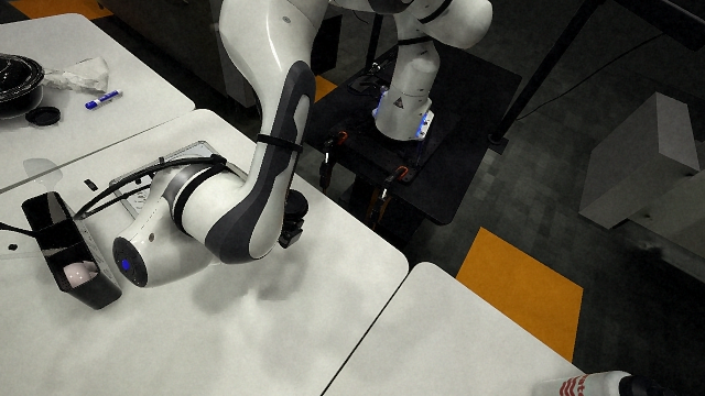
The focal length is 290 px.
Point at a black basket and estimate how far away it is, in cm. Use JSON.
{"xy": [95, 290], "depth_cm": 57.3}
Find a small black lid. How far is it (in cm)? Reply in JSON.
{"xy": [38, 118], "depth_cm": 89.7}
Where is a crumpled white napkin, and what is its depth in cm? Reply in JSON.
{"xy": [80, 76], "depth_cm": 99.0}
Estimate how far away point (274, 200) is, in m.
0.36
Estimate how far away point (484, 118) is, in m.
1.12
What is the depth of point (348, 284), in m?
0.74
